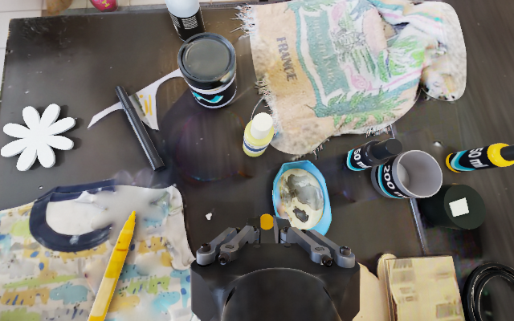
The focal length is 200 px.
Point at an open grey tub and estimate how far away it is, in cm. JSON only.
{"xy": [389, 176], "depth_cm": 26.9}
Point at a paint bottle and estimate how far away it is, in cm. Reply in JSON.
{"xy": [487, 159], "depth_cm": 26.8}
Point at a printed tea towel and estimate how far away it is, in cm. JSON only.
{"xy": [321, 79], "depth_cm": 33.5}
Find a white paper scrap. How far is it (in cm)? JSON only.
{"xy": [144, 111], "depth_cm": 30.3}
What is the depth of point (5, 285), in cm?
24.5
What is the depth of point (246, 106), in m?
0.320
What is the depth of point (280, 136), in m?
0.311
